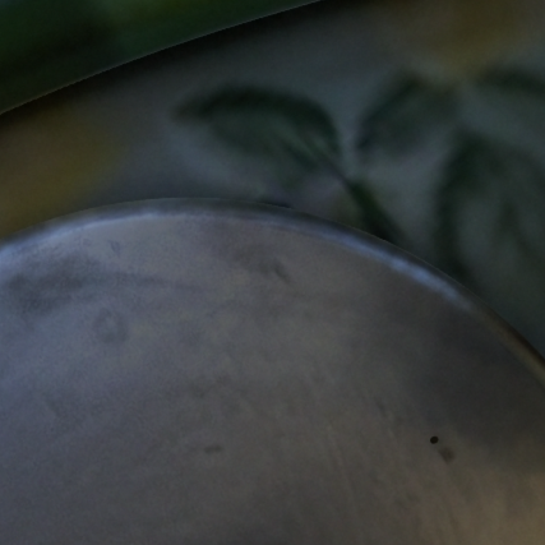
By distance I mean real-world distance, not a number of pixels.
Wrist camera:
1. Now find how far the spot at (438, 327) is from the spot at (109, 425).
5.5 cm
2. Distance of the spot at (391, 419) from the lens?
12.0 cm
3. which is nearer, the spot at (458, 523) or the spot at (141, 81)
The spot at (458, 523)
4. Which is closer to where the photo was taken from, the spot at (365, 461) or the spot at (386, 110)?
The spot at (365, 461)
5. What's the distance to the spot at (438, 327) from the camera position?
12.4 cm
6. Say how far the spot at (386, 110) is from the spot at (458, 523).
7.9 cm
